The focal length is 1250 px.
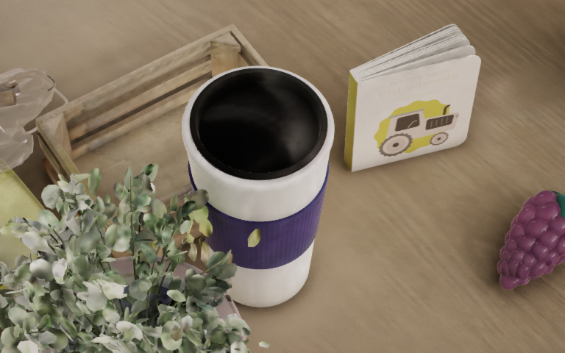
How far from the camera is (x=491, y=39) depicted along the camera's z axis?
0.983 metres

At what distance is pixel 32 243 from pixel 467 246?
35.8cm

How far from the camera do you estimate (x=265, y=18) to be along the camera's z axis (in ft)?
3.271

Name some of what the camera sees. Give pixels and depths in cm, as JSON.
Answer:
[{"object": "white cup", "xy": [285, 248], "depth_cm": 77.2}, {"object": "white book", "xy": [426, 98], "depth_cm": 86.2}]

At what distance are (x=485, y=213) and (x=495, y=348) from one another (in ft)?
0.351

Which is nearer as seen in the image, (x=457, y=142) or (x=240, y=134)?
(x=240, y=134)

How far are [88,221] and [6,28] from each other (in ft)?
1.295

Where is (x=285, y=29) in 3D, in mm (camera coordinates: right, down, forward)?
(2, -117, 990)

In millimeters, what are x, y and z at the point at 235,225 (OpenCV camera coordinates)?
(-28, 29, 744)

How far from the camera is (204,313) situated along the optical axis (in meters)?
0.631

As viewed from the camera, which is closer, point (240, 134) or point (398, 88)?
point (240, 134)

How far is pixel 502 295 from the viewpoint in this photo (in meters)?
0.848

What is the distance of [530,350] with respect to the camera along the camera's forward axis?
0.823m

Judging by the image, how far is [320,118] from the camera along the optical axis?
0.733 metres

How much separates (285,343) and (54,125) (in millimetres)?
217

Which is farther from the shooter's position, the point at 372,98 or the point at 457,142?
the point at 457,142

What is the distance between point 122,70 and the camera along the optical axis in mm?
965

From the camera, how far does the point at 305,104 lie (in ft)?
2.454
